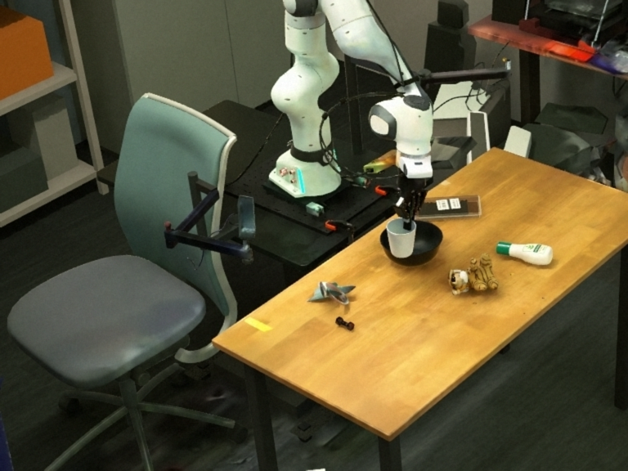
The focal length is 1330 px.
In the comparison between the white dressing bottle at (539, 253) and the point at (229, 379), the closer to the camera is the white dressing bottle at (539, 253).
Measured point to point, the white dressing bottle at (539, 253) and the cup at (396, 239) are 0.4 metres apart.
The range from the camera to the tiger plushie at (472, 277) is 3.4 metres.
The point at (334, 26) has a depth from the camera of 3.4 metres.
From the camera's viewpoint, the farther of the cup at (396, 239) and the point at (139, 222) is the point at (139, 222).
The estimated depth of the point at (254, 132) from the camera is 4.3 metres.
